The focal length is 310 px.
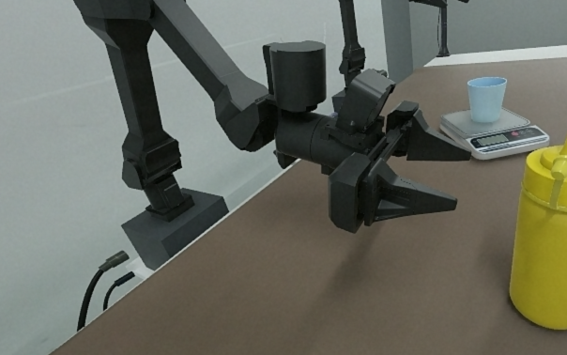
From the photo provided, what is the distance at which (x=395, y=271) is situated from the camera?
376 millimetres

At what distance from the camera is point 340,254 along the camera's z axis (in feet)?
1.42

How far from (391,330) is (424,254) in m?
0.12

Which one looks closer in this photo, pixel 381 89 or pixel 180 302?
pixel 381 89

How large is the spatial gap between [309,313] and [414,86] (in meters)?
0.95

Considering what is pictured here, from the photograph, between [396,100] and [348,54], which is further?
[348,54]

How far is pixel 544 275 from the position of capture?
0.759ft

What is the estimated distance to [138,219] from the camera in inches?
27.09

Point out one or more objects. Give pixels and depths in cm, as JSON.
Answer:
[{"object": "light blue cup", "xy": [487, 98], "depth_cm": 54.3}, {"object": "yellow seasoning bottle", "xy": [547, 281], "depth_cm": 23.1}]

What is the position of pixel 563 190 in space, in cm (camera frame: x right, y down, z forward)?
(20.9, 1.0, 19.0)

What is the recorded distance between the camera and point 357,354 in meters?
0.31

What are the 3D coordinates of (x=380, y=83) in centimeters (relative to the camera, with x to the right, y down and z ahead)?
(9.4, -8.9, 26.7)

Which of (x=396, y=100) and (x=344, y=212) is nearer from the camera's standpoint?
(x=344, y=212)

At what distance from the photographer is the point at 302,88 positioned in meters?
0.30

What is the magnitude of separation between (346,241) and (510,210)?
248mm

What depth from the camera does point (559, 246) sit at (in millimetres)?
210

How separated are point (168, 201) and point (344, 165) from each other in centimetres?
46.5

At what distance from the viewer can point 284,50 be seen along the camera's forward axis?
0.29m
